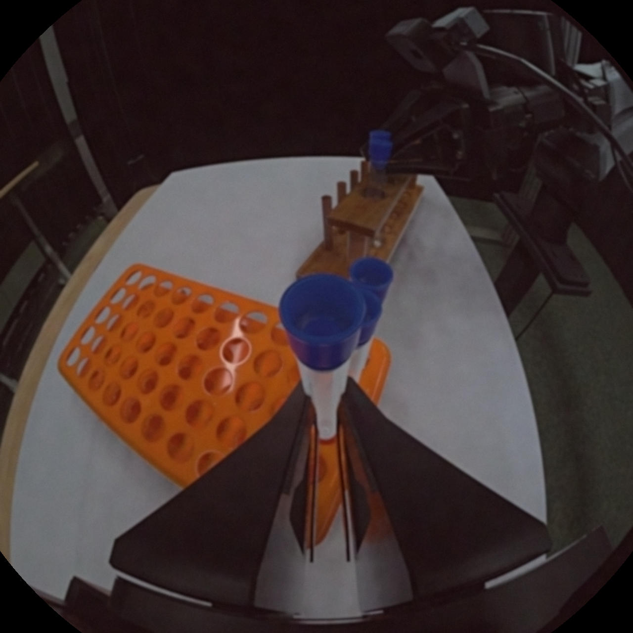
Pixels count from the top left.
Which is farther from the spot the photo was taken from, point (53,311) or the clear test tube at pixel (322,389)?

point (53,311)

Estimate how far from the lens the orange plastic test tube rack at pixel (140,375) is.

approx. 14.7 centimetres

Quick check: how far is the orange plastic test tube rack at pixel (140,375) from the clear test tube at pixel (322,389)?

approx. 14.1 centimetres

